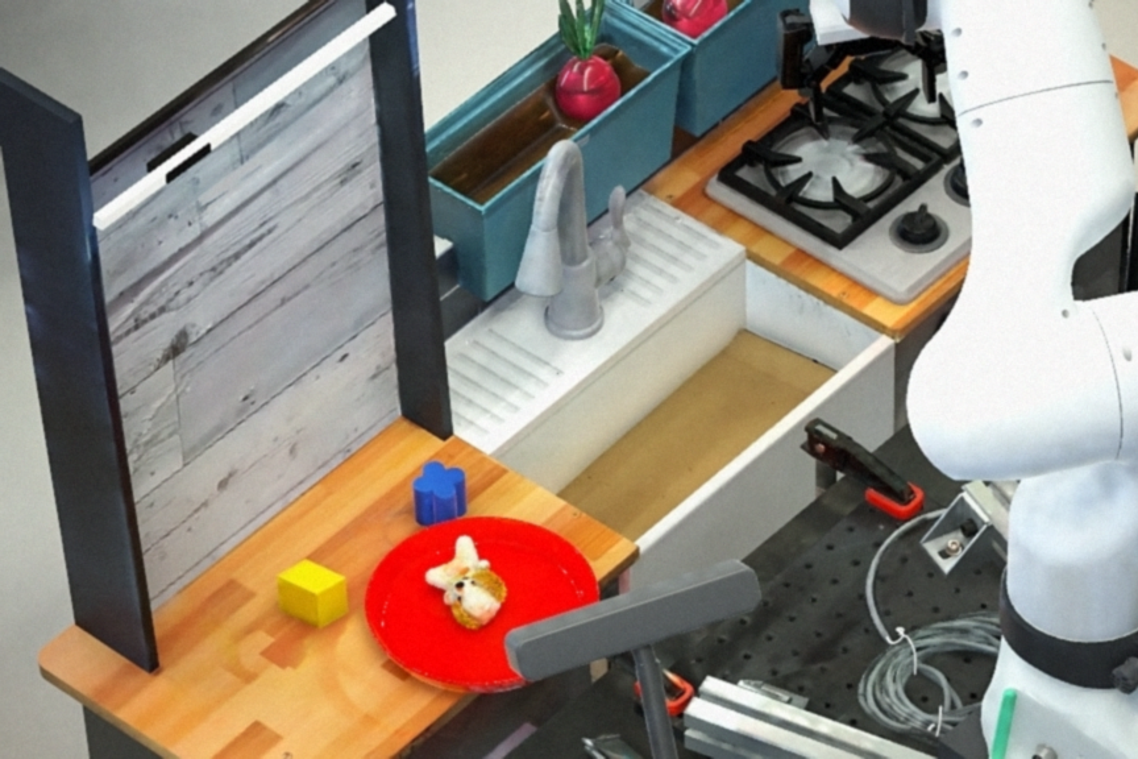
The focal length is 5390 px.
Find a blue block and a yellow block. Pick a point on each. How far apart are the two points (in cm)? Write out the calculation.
Blue block: pixel (449, 485), depth ≈ 426.2 cm
Yellow block: pixel (308, 601), depth ≈ 418.9 cm
Gap in the image plane ≈ 13.9 cm
Depth gap = 426.2 - 418.9 = 7.3 cm
Straight-line distance = √(gap in the image plane² + depth gap²) = √(13.9² + 7.3²) = 15.7 cm
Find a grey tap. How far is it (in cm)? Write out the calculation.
Location: (544, 265)
Edges: (545, 297), (579, 149)
Span in pixels = √((579 - 545)² + (297 - 149)²) = 152 px
Actual span ≈ 12.5 cm
Depth = focal length × actual span / span in pixels = 5390 × 12.5 / 152 = 443.3 cm
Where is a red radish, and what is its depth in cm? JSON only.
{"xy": [576, 88], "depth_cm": 443.0}
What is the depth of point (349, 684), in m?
4.161
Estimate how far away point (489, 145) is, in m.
4.389
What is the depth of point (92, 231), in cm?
387.7
